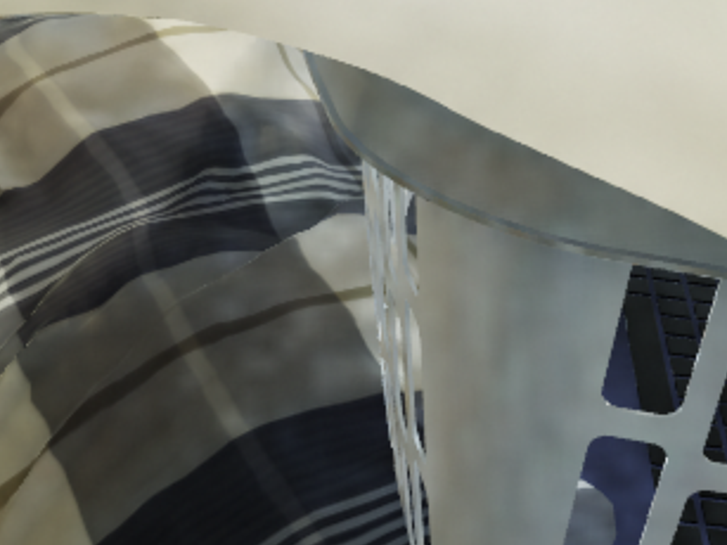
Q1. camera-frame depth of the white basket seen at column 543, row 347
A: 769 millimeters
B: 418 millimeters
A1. B: 418 millimeters

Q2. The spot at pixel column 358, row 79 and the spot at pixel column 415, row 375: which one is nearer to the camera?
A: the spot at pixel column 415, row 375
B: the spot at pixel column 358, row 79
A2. B: the spot at pixel column 358, row 79

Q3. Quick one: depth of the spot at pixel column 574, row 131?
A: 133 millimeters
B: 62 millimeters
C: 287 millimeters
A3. C: 287 millimeters

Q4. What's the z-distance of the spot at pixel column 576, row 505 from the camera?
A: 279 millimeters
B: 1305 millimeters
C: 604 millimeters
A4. C: 604 millimeters

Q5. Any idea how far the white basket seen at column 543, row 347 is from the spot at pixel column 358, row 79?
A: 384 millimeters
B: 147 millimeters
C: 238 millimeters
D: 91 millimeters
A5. D: 91 millimeters

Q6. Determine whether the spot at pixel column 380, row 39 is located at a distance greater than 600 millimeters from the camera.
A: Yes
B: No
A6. B: No

